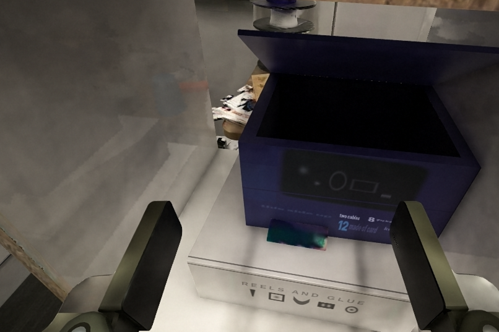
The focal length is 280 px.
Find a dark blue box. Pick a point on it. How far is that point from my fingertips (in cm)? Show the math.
Where the fingertips would meet: at (286, 190), depth ≈ 11.9 cm
Dark blue box: at (315, 161), depth ≈ 21.3 cm
Forward = object depth − fingertip depth = 21.3 − 11.9 = 9.4 cm
Right of the fingertips ≈ 2.1 cm
Down from the fingertips ≈ -1.0 cm
Total distance = √(forward² + right² + down²) = √(9.4² + 2.1² + (-1.0)²) = 9.7 cm
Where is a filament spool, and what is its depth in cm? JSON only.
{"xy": [269, 23], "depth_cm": 91.0}
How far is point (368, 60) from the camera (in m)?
0.22
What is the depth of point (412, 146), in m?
0.31
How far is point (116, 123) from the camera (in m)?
0.23
